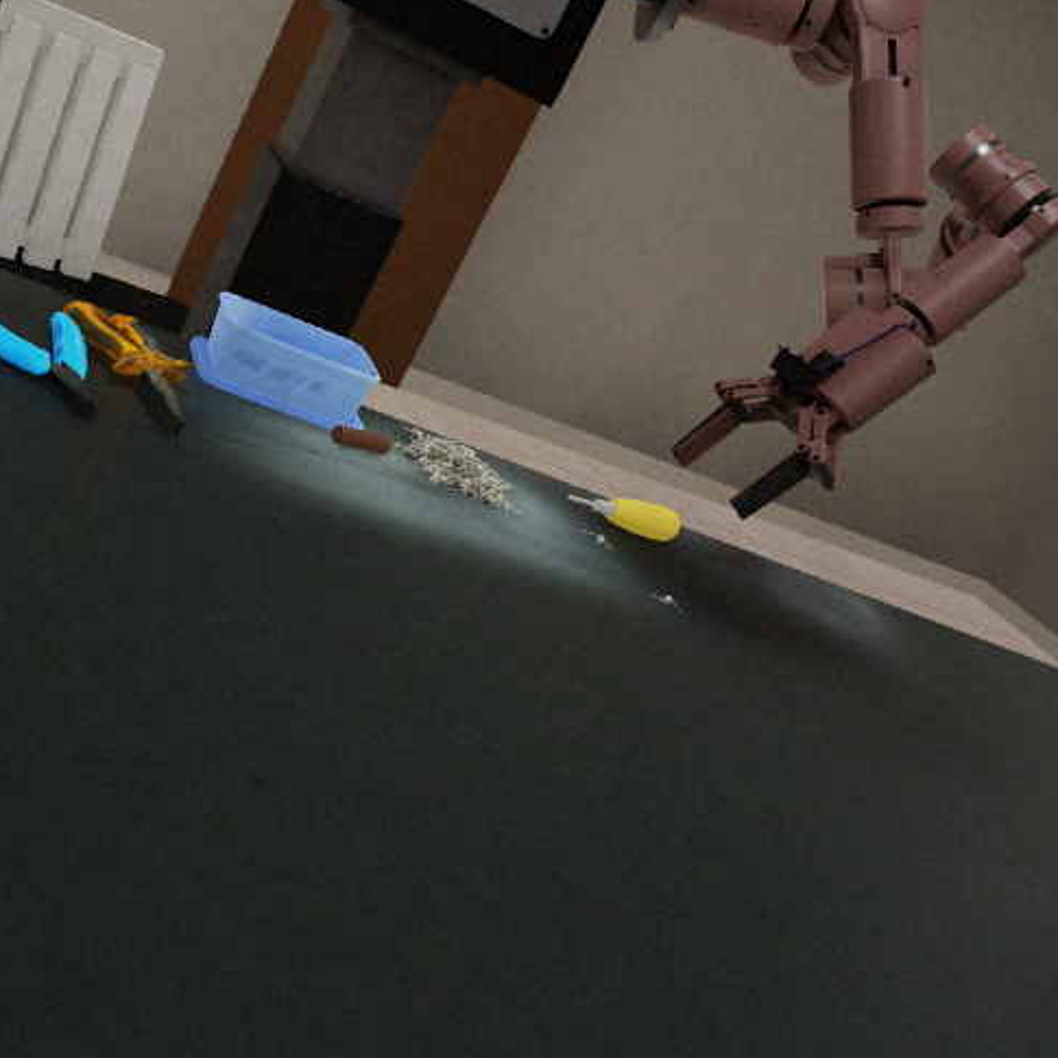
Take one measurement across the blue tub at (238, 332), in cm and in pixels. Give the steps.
Real size: about 11.0 cm
Opposite edges: (211, 330), (368, 390)
Apparent size = sqrt((368 - 211)^2 + (390 - 330)^2) = 168 px
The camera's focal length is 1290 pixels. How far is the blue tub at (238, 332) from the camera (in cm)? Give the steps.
Depth = focal length * real size / apparent size = 1290 * 11.0 / 168 = 84.5 cm
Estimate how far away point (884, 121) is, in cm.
124.7
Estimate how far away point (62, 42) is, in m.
2.048
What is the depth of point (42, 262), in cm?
215.0
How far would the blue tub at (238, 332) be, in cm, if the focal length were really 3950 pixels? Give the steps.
Depth = focal length * real size / apparent size = 3950 * 11.0 / 168 = 258.6 cm
